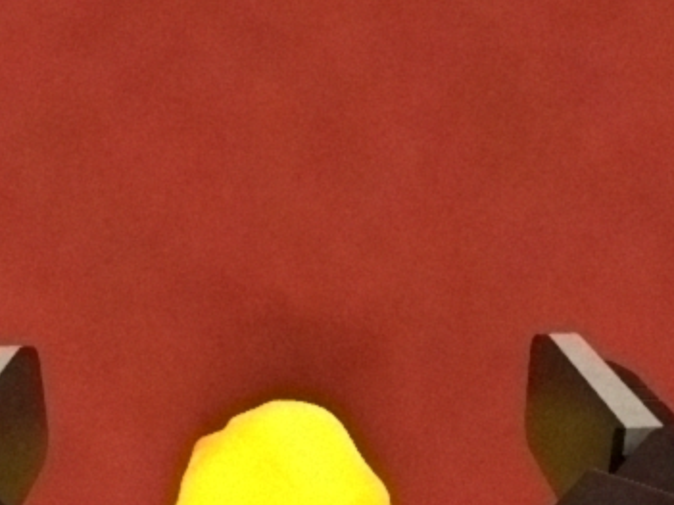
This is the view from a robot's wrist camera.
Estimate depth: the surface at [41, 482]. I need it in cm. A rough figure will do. About 29 cm
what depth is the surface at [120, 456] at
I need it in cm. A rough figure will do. About 29 cm
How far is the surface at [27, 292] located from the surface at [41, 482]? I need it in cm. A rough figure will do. About 7 cm
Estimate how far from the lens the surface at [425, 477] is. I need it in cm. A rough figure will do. About 30 cm
